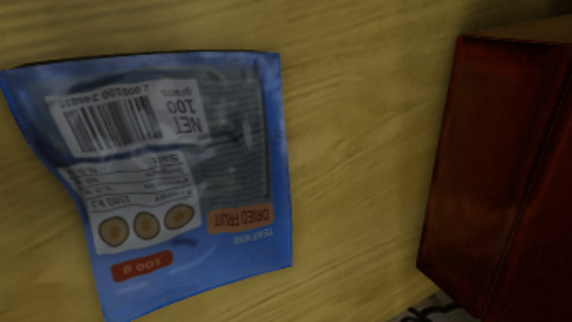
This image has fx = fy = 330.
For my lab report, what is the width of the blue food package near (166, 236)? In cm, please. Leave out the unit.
12.0

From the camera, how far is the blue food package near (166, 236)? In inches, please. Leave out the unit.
7.5

